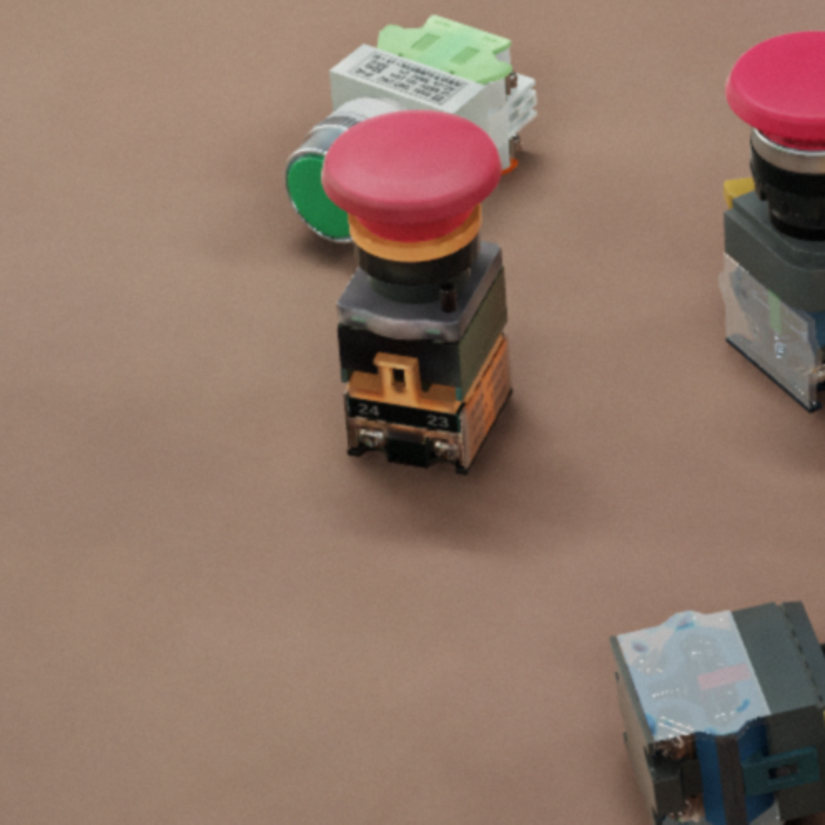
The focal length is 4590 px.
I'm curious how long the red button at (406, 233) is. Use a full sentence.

At its longest, the red button at (406, 233) measures roughly 8.2 centimetres.

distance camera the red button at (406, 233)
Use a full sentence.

By my estimate, the red button at (406, 233) is 98.4 centimetres from the camera.

